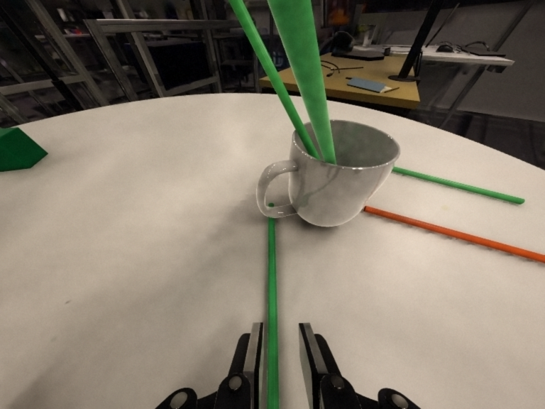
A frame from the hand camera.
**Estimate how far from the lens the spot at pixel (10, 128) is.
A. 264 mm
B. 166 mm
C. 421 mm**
A

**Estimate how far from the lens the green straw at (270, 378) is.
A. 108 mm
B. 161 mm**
A

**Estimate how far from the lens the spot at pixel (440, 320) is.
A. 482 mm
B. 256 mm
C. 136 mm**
C

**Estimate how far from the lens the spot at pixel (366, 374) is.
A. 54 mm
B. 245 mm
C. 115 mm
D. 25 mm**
C

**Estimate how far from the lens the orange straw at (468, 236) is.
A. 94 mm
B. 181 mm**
B

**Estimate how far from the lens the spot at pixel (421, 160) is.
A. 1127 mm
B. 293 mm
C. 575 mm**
B

